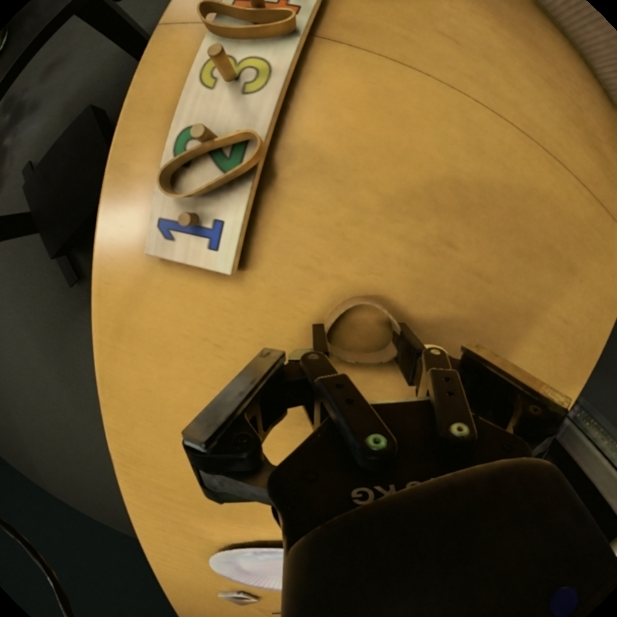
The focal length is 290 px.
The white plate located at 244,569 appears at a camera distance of thirty centimetres.
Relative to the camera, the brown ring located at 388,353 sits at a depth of sixteen centimetres.
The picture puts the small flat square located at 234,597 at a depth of thirty-six centimetres.
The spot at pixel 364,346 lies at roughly seventeen centimetres from the camera.
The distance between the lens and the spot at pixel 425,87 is twelve centimetres.
